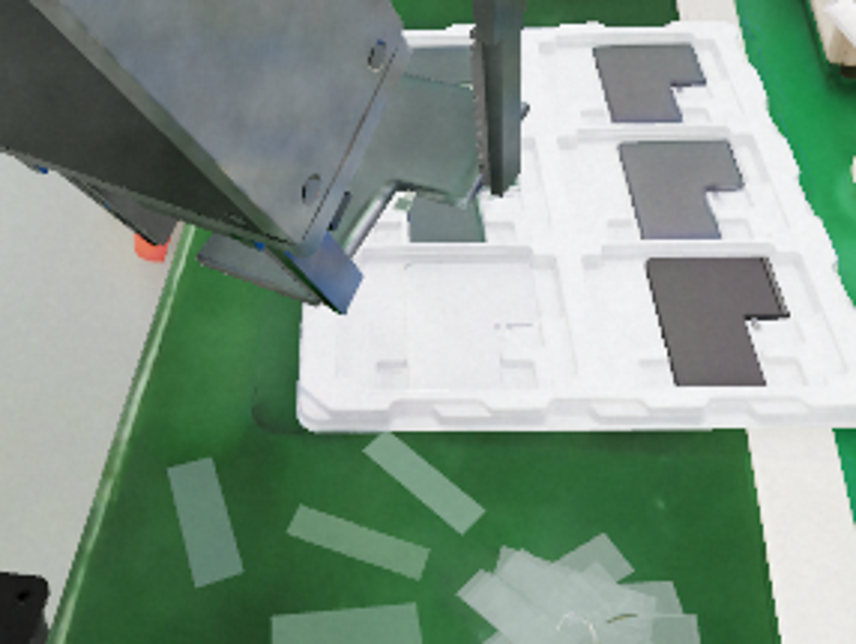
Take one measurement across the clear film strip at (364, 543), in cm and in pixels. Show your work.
Actual span ≈ 6.1 cm
Endpoints: (293, 519), (424, 564)
Apparent span = √((424 − 293)² + (564 − 519)²) = 139 px
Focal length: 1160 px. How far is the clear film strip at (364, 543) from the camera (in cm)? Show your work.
Distance from the camera = focal length × actual span / apparent span = 1160 × 6.1 / 139 = 50.9 cm
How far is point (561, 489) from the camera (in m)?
0.527
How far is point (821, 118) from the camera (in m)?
0.722
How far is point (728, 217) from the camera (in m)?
0.643
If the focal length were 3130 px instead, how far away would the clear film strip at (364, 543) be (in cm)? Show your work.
Distance from the camera = focal length × actual span / apparent span = 3130 × 6.1 / 139 = 137.4 cm
